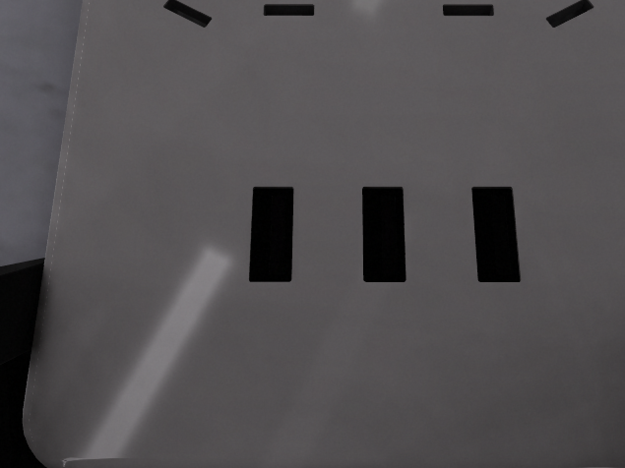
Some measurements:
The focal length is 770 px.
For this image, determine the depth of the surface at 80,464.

8.6 cm

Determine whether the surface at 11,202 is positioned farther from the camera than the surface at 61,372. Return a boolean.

true

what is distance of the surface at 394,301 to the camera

9.1 cm

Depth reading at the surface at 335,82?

10.3 cm

